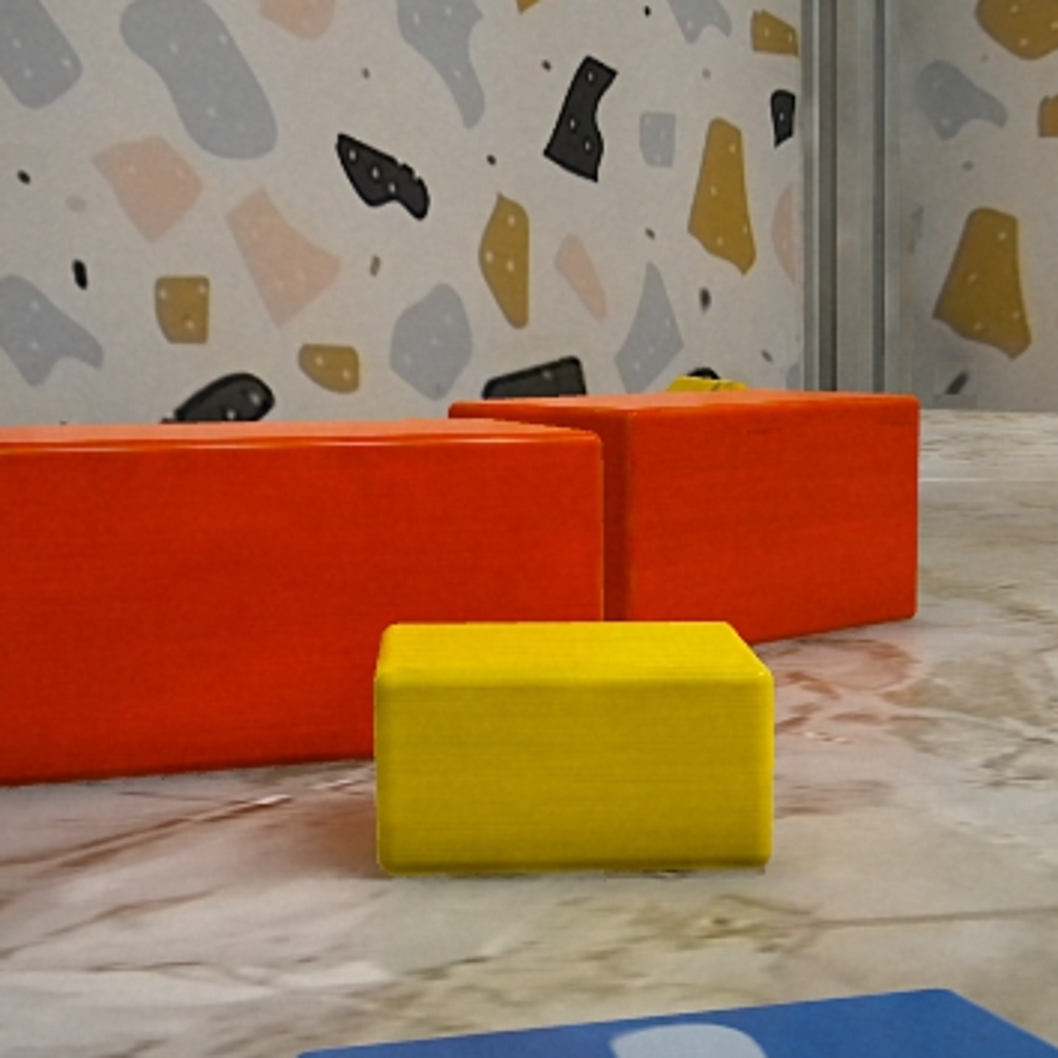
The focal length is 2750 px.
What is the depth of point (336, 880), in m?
0.198
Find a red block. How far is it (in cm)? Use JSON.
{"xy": [246, 533], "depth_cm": 23.7}
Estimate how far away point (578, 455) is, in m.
0.251
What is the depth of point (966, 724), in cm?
27.1
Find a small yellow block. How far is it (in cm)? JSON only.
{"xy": [527, 751], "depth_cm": 19.7}
